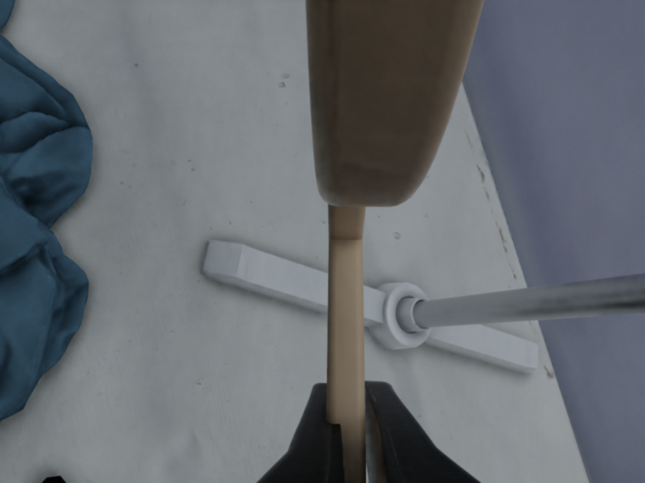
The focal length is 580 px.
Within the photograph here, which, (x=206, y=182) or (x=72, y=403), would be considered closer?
(x=72, y=403)

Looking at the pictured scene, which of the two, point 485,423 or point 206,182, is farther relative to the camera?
point 485,423

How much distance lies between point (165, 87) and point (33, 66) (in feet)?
0.34

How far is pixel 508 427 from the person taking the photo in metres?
0.59

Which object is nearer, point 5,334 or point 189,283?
point 5,334

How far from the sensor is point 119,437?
402mm

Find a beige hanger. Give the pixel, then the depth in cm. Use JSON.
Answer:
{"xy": [370, 55], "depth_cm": 2.3}

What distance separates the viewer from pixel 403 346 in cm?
51.1

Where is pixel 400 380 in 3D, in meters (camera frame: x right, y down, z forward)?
(0.072, 0.129, 0.534)

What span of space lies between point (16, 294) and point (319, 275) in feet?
0.78

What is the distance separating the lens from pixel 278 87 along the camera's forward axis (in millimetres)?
540

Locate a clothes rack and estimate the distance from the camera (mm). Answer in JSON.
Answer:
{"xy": [459, 333], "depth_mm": 551}

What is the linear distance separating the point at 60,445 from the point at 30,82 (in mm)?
244

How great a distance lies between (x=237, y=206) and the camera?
1.604ft

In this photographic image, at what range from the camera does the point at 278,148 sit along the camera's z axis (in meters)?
0.52

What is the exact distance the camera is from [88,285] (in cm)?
40.5

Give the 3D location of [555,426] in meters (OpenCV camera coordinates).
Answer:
(0.252, 0.200, 0.625)

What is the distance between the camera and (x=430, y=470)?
2.76 inches

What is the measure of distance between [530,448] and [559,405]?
0.219 feet
